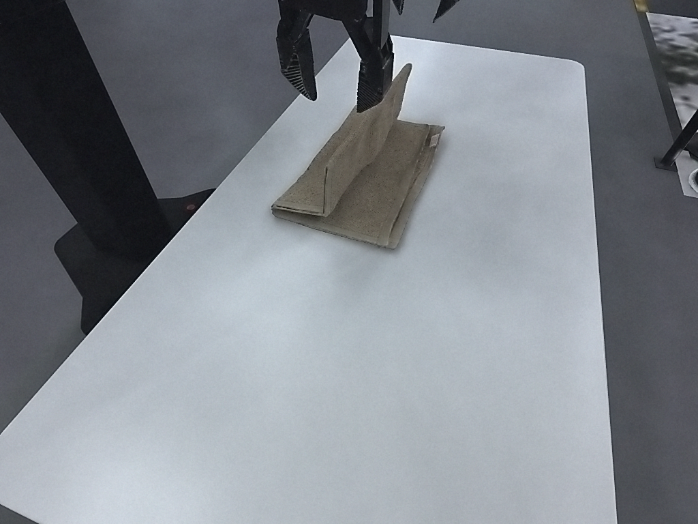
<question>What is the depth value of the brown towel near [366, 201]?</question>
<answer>Close to 629 mm.</answer>
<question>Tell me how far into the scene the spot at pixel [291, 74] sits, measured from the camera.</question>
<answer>Looks like 420 mm.</answer>
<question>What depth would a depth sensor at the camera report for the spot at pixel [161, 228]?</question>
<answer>Close to 1196 mm.</answer>
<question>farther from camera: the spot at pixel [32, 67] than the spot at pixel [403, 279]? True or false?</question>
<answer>True.</answer>
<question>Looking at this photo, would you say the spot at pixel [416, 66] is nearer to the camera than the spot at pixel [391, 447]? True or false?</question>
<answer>False.</answer>
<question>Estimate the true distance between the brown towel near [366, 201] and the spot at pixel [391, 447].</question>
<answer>It comes to 361 mm.</answer>
